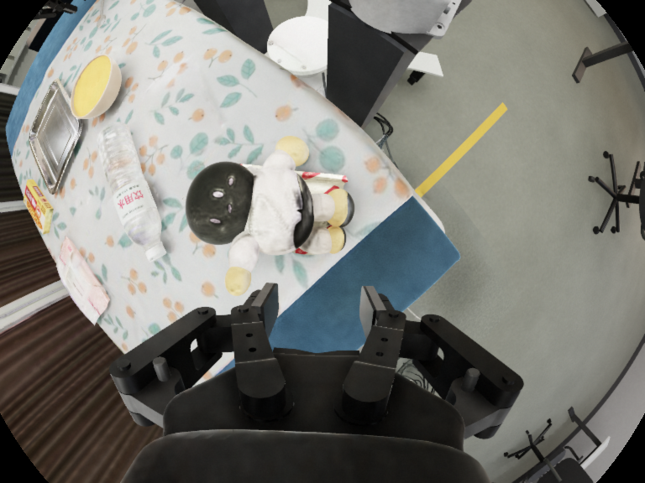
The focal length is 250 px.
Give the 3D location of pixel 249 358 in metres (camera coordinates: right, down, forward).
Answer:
(-0.022, 0.035, 0.067)

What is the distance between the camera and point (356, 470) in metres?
0.019

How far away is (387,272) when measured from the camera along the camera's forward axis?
13.30 inches

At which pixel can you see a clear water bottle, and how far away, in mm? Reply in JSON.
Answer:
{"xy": [147, 225], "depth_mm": 280}

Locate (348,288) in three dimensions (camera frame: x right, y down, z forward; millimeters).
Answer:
(37, 66, 343)

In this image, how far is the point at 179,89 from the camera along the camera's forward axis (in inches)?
11.29

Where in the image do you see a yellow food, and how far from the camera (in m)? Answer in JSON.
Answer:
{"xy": [99, 65], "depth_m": 0.225}

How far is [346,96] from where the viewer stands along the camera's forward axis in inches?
22.87

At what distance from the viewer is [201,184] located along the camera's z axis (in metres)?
0.207

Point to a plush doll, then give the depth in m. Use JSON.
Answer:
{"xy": [283, 205], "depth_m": 0.224}

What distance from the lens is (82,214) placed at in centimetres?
32.3

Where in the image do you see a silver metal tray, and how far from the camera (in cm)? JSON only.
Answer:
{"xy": [61, 145], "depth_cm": 29.2}

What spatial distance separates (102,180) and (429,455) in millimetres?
511

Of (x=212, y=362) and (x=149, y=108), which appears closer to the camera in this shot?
(x=212, y=362)

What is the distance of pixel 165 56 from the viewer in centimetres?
27.4

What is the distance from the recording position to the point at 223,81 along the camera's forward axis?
0.286 m

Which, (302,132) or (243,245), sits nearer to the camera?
(243,245)

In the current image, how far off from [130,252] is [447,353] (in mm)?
444

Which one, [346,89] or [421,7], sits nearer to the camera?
[421,7]

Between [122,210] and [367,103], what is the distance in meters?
0.550

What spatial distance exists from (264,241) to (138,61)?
16.07 inches
